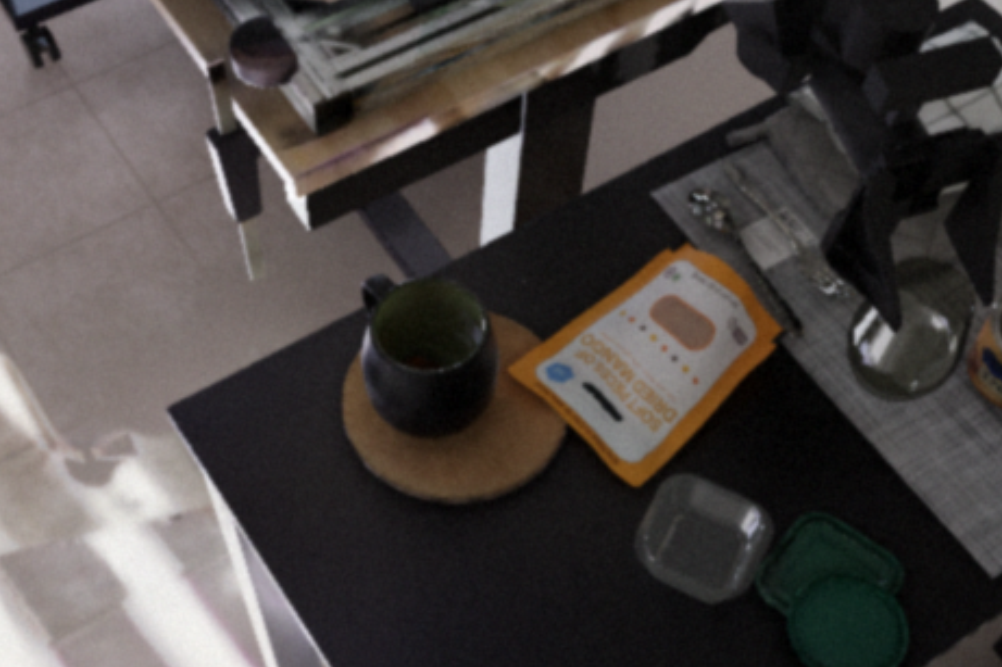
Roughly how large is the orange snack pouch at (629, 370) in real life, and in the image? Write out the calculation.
Physical span ≈ 18.4 cm
Edges: (574, 429), (728, 266)
Apparent span = sqrt((728 - 574)^2 + (429 - 266)^2) = 224 px
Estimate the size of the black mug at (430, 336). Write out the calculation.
Physical span ≈ 12.4 cm
Edges: (430, 275), (430, 440)
Apparent span = 440 - 275 = 165 px
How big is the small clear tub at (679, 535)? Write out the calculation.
Physical span ≈ 9.0 cm
Edges: (647, 511), (758, 567)
Apparent span = sqrt((758 - 647)^2 + (567 - 511)^2) = 124 px
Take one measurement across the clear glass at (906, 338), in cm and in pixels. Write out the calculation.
Physical span ≈ 11.5 cm
Edges: (886, 399), (934, 256)
Apparent span = sqrt((934 - 886)^2 + (399 - 256)^2) = 151 px
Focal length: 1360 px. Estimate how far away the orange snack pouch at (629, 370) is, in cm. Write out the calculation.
Distance = focal length * physical span / apparent span = 1360 * 18.4 / 224 = 111.7 cm
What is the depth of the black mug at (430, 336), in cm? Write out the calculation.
Distance = focal length * physical span / apparent span = 1360 * 12.4 / 165 = 102.2 cm
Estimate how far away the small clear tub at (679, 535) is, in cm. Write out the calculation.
Distance = focal length * physical span / apparent span = 1360 * 9.0 / 124 = 98.7 cm
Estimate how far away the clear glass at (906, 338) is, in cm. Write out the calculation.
Distance = focal length * physical span / apparent span = 1360 * 11.5 / 151 = 103.6 cm
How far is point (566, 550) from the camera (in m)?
1.029
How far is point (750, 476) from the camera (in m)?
1.063
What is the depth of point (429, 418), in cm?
100.5
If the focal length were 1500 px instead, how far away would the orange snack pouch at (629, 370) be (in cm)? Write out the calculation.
Distance = focal length * physical span / apparent span = 1500 * 18.4 / 224 = 123.2 cm
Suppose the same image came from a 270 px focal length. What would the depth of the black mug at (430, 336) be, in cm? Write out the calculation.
Distance = focal length * physical span / apparent span = 270 * 12.4 / 165 = 20.3 cm
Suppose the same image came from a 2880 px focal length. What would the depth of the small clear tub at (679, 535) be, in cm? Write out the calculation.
Distance = focal length * physical span / apparent span = 2880 * 9.0 / 124 = 209.0 cm
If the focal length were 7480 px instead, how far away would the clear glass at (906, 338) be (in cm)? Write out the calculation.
Distance = focal length * physical span / apparent span = 7480 * 11.5 / 151 = 569.7 cm
